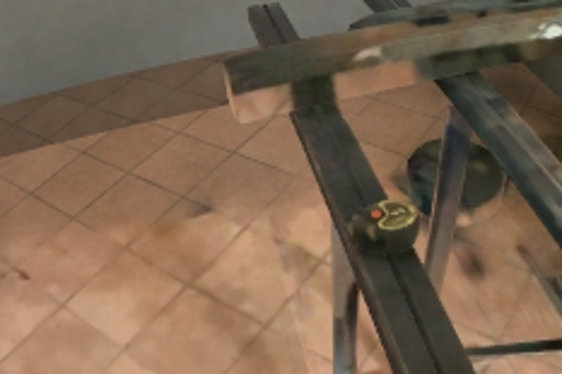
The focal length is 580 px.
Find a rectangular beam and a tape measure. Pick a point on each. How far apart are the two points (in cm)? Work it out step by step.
Rectangular beam: at (418, 39), depth: about 79.9 cm
Tape measure: at (370, 225), depth: about 61.3 cm
Gap across the image: about 29.2 cm
Depth gap = 79.9 - 61.3 = 18.6 cm
Distance = sqrt(gap across the image^2 + depth gap^2) = sqrt(29.2^2 + 18.6^2) = 34.6 cm
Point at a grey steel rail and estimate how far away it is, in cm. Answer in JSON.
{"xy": [495, 114], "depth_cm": 78.8}
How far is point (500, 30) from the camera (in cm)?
82.2
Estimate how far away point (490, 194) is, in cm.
192.1
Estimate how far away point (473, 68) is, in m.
0.864
